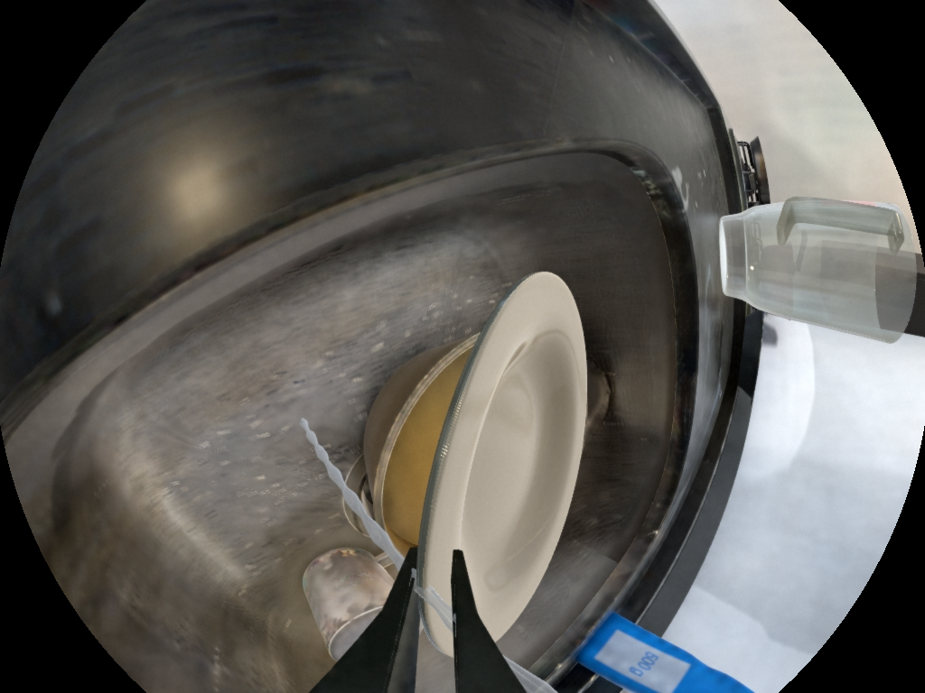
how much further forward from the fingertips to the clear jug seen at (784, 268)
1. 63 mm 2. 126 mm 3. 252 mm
2
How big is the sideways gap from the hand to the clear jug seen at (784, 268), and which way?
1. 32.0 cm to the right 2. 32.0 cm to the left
1
